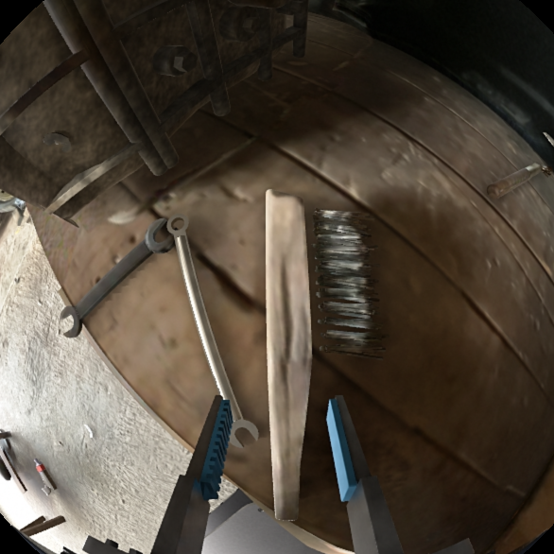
Checking the grey open-end wrench at <140, 252> against the wooden wire brush at <291, 278>, the one with less depth is the wooden wire brush.
The camera sees the surface at <149, 110> at a depth of 12.2 cm.
Between the surface at <429, 53> and the silver combination wrench at <201, 319>, the one more in the foreground is the silver combination wrench at <201, 319>.
Seen from the camera, the small round brush at <493, 189> lies further off than the surface at <197, 7> by about 8.5 cm.
By my estimate, the surface at <233, 496> is 49.7 cm from the camera.
The image puts the surface at <285, 27> at a depth of 17.1 cm.
The distance between the lens and the surface at <220, 367> is 14.8 cm.
